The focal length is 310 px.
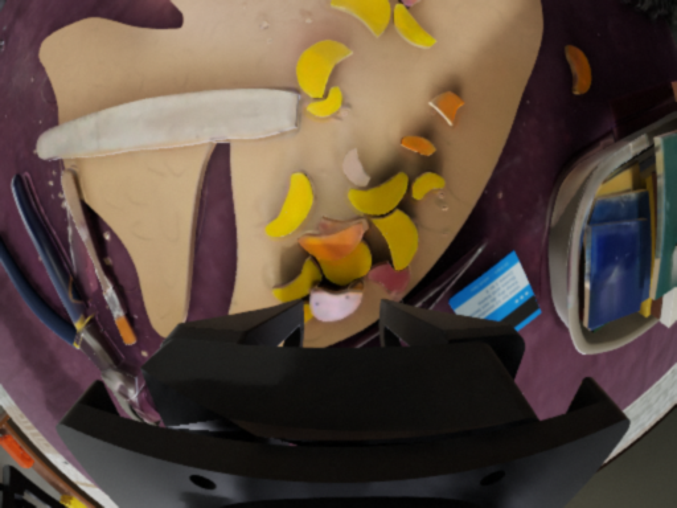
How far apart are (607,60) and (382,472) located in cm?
24.2

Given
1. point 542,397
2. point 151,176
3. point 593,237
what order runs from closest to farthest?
point 593,237, point 151,176, point 542,397

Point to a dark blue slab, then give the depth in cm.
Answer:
[608, 275], 12.0 cm

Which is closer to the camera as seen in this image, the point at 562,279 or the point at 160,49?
the point at 160,49

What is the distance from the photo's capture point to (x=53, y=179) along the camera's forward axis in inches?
5.57

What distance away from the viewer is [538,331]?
177mm

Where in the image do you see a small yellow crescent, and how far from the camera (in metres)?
(433, 181), 0.136 metres

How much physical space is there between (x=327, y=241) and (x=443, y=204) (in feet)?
0.20

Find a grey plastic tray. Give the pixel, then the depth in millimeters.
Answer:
(571, 217), 127 millimeters

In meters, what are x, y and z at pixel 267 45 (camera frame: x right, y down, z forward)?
(-0.033, -0.097, 0.118)

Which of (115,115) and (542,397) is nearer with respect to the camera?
(115,115)

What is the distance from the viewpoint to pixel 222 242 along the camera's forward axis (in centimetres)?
15.7

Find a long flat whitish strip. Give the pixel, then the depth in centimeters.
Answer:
(144,118), 12.3 centimeters

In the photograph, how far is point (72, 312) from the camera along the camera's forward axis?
0.520ft

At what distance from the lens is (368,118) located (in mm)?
130

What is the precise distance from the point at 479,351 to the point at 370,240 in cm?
10.1

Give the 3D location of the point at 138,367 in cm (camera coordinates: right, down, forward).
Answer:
(-14.7, 8.3, 18.3)

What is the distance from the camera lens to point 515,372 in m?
0.06

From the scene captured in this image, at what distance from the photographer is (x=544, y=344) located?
0.594 ft

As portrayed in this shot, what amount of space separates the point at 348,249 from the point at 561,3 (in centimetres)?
20.2

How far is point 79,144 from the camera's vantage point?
12.5cm

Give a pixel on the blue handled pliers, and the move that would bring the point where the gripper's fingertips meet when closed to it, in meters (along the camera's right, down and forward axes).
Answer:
(124, 379), offset (-0.158, 0.065, 0.039)
